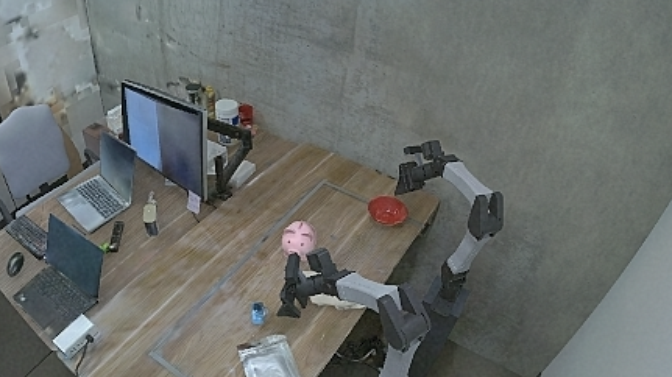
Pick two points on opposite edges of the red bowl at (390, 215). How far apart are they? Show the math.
Real span ≈ 16.4 cm
Edges: (368, 211), (408, 211)
Span in pixels = 408 − 368 = 40 px
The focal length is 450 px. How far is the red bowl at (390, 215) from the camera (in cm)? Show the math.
Depth = focal length × real span / span in pixels = 450 × 16.4 / 40 = 184.5 cm
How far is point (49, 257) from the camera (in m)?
1.480
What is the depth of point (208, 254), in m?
1.580
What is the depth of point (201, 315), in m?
1.392
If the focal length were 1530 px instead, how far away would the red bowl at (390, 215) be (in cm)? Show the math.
Depth = focal length × real span / span in pixels = 1530 × 16.4 / 40 = 627.3 cm
